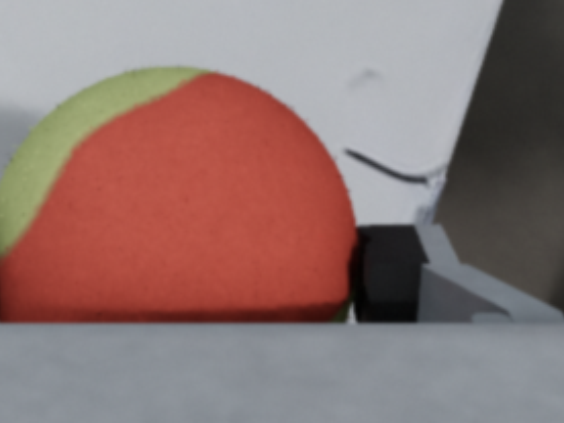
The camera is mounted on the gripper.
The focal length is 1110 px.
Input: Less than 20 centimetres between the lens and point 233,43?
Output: no
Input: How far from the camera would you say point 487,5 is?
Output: 37.1 centimetres
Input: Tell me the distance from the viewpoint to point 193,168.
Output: 17.2 centimetres
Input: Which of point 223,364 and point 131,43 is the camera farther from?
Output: point 131,43
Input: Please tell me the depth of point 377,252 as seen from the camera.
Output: 18.7 centimetres
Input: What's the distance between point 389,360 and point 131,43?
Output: 19.2 centimetres
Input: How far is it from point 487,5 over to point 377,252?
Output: 20.6 centimetres
